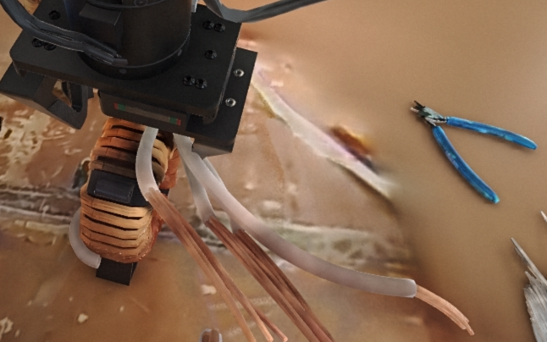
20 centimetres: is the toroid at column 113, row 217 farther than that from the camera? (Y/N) Y
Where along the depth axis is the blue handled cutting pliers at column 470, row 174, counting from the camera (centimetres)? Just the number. 51.6
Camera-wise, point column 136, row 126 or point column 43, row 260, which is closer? point column 136, row 126
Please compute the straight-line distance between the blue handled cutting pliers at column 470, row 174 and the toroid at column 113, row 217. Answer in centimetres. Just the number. 37.8
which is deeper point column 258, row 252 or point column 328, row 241 point column 328, row 241
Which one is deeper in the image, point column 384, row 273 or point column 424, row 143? point column 424, row 143
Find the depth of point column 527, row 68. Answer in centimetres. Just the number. 73.8
